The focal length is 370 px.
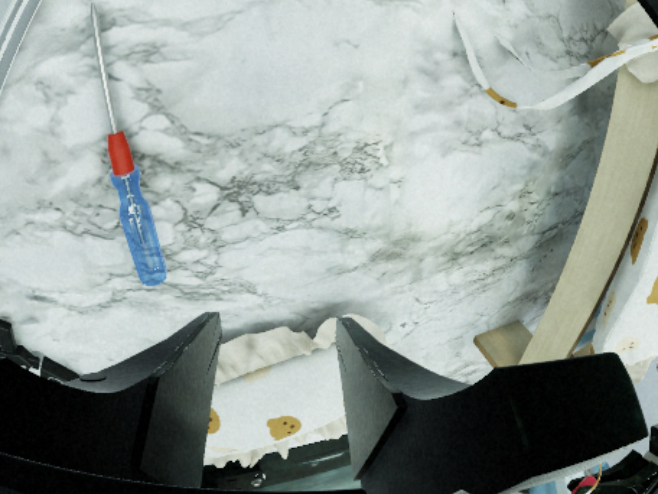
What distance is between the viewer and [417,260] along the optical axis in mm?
352

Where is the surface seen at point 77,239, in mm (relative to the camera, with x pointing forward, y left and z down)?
(225, 178, -9)

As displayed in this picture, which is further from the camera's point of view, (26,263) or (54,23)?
(26,263)

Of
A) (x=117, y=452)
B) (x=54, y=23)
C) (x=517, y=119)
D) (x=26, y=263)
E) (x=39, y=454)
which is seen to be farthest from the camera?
(x=517, y=119)

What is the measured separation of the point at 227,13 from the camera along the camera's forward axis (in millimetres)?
190

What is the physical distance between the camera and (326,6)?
207mm

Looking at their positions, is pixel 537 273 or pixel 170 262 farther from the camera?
pixel 537 273

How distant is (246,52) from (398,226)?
0.188 meters

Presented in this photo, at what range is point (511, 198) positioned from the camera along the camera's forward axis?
1.160ft

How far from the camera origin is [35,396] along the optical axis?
35mm

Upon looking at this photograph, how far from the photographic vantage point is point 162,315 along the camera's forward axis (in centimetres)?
28.4

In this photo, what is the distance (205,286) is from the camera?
28.5 centimetres

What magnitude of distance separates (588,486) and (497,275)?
0.963ft

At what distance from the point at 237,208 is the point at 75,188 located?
0.380 feet

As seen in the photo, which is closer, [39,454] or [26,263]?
[39,454]

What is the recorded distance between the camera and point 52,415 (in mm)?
38

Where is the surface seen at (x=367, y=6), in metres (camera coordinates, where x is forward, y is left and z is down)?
(0.215, -0.029, -0.160)

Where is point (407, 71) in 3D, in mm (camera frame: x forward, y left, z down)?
(249, -59, -127)

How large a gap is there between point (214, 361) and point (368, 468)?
70mm

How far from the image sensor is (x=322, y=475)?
56.8cm

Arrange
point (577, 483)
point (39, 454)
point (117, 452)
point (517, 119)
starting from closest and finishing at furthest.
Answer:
point (39, 454), point (117, 452), point (517, 119), point (577, 483)

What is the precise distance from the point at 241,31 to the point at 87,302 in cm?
23.1

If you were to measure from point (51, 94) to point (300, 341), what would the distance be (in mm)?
272
